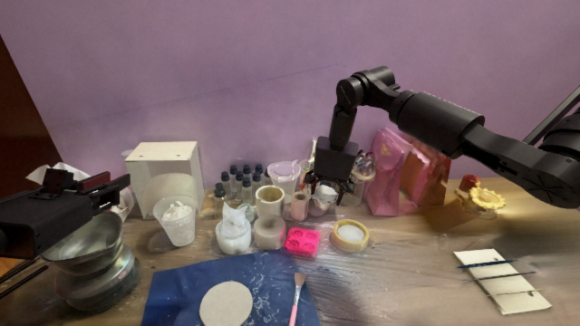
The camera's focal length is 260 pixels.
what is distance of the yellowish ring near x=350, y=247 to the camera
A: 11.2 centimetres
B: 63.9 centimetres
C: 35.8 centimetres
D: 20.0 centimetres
B

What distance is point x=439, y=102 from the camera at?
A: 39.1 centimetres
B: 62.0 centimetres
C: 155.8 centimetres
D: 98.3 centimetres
A

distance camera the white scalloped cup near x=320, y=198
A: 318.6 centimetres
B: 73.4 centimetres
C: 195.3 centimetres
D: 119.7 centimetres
B

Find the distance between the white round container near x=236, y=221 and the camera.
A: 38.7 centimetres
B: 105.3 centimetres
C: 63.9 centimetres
C

